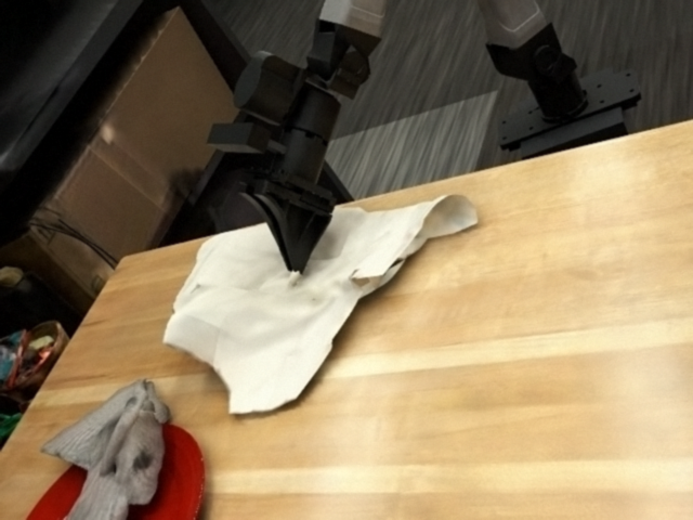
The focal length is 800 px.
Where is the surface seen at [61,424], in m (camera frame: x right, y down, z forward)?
(-0.372, 0.214, 1.044)

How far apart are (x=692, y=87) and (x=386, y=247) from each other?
196.3cm

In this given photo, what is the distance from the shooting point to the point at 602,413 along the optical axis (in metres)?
0.635

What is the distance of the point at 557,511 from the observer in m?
0.596

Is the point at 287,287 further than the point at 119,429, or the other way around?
the point at 287,287

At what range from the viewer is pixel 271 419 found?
2.740 feet

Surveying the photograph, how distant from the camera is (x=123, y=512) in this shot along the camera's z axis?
0.814 meters

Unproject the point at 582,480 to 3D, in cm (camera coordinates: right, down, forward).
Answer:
(17.7, 16.6, 60.4)

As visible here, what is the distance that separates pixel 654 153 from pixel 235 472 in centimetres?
53.4

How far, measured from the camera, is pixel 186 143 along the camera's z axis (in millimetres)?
1964

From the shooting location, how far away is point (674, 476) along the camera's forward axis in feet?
1.866

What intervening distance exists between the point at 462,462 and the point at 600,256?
9.36 inches

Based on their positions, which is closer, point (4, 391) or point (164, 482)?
point (164, 482)

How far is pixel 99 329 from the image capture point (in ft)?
3.839

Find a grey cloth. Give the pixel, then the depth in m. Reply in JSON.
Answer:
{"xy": [133, 449], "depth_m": 0.834}

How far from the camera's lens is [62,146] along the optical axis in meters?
1.754

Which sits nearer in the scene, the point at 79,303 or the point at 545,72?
the point at 545,72

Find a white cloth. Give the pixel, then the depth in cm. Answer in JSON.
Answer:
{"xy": [235, 274], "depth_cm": 98.5}

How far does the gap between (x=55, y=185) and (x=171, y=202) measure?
13.21 inches
